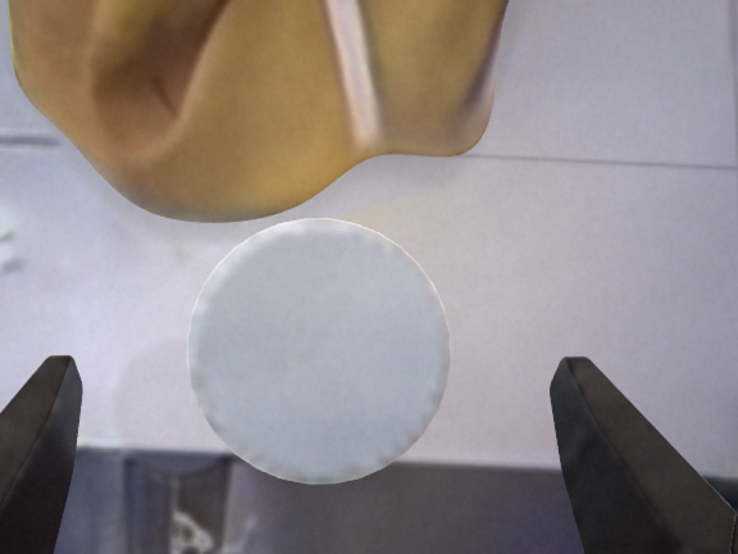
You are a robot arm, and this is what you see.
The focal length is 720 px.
Is point column 160, row 33 less than 50 cm from where the fingers end?
=> Yes
Are my finger tips less than 20 cm off from point column 212, row 3?
=> No
Does the end effector need a leftward or rightward shift to align with point column 218, row 313?
=> left
